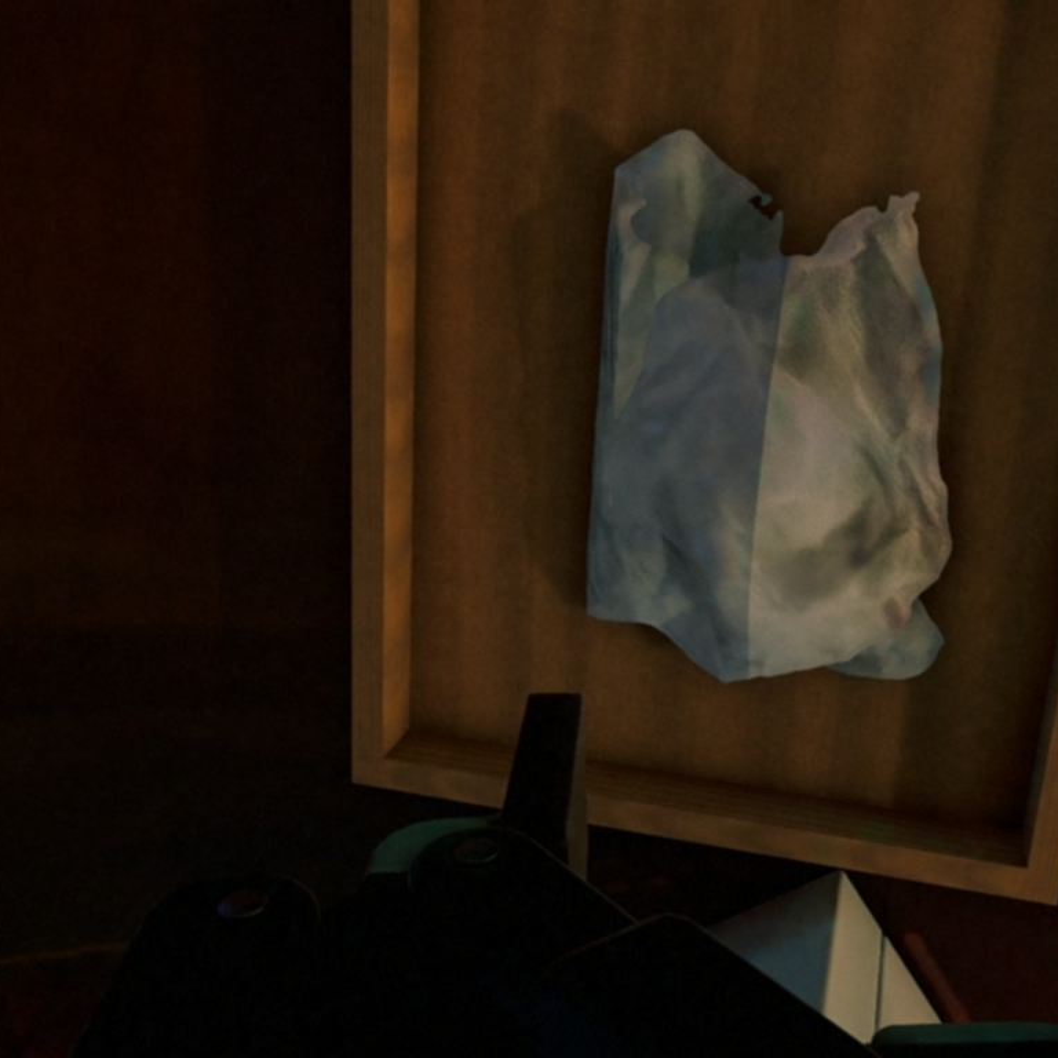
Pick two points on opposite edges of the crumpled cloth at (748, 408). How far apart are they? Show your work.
Physical size: about 7.4 cm
Opposite edges: (598, 399), (938, 420)
Size in the image = sqrt((938 - 598)^2 + (420 - 399)^2) = 341 px
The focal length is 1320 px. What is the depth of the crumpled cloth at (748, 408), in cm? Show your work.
Depth = focal length * physical size / size in the image = 1320 * 7.4 / 341 = 28.6 cm
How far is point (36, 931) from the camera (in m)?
0.397
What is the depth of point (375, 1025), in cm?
10.8
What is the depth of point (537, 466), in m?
0.311
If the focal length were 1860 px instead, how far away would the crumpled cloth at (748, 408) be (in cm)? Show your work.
Depth = focal length * physical size / size in the image = 1860 * 7.4 / 341 = 40.4 cm
